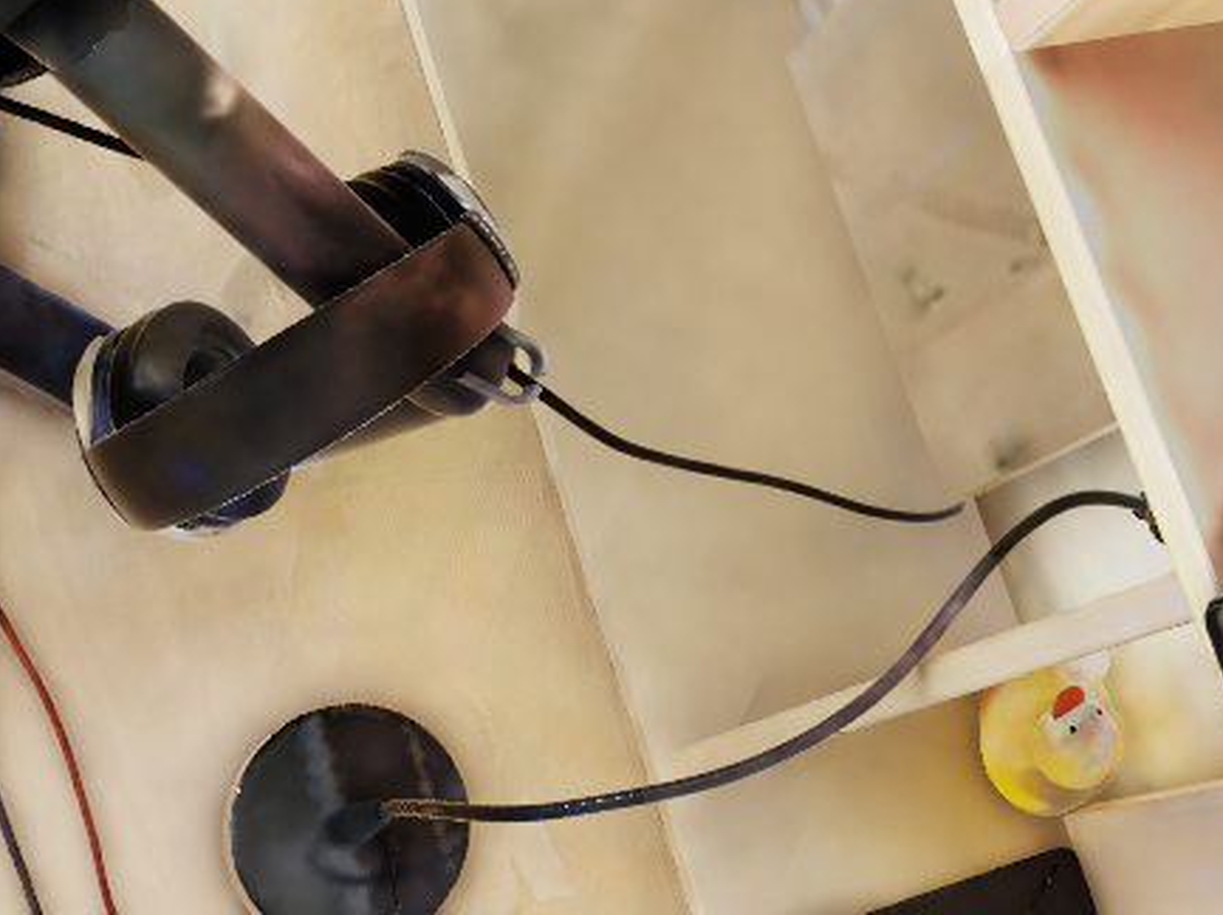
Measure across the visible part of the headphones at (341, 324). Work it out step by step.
Actual size ~ 18.7 cm
Endpoints: (90, 481), (499, 226)
Apparent size = sqrt((499 - 90)**2 + (481 - 226)**2) = 482 px
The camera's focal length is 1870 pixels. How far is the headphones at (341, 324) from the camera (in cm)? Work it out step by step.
Distance from the camera = focal length * actual size / apparent size = 1870 * 18.7 / 482 = 72.5 cm
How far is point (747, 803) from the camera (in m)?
1.012
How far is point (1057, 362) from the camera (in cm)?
100.7
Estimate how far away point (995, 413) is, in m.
1.065
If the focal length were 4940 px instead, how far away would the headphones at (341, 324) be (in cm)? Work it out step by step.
Distance from the camera = focal length * actual size / apparent size = 4940 * 18.7 / 482 = 191.7 cm
